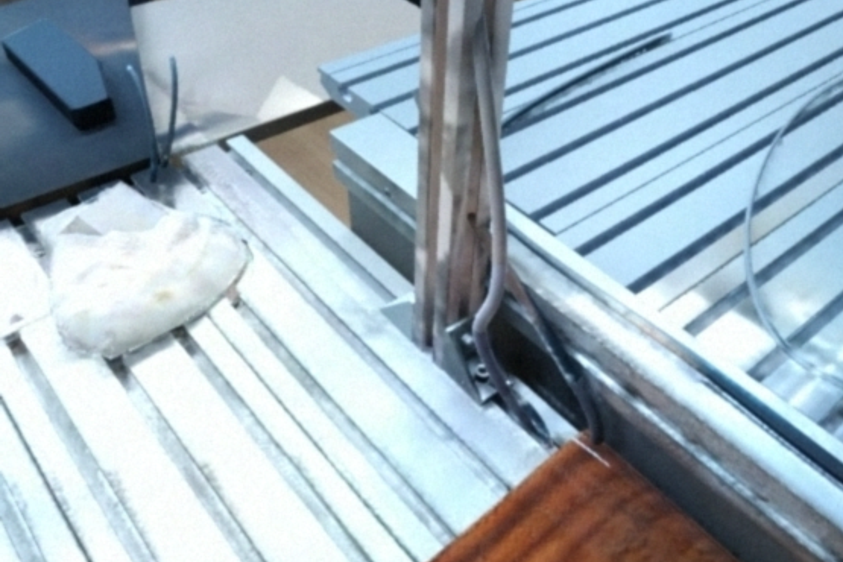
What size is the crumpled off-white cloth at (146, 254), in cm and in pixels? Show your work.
Real span ≈ 11.9 cm
Endpoints: (48, 306), (215, 218)
Span in pixels = √((215 - 48)² + (306 - 218)²) = 189 px
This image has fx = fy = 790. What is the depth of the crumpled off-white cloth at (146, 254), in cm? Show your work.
Distance from the camera = focal length × real span / span in pixels = 790 × 11.9 / 189 = 49.7 cm
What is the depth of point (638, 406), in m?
0.40
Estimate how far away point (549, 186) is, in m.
0.50
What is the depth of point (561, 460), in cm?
43.0
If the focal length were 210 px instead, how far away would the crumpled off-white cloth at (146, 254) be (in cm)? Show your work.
Distance from the camera = focal length × real span / span in pixels = 210 × 11.9 / 189 = 13.2 cm
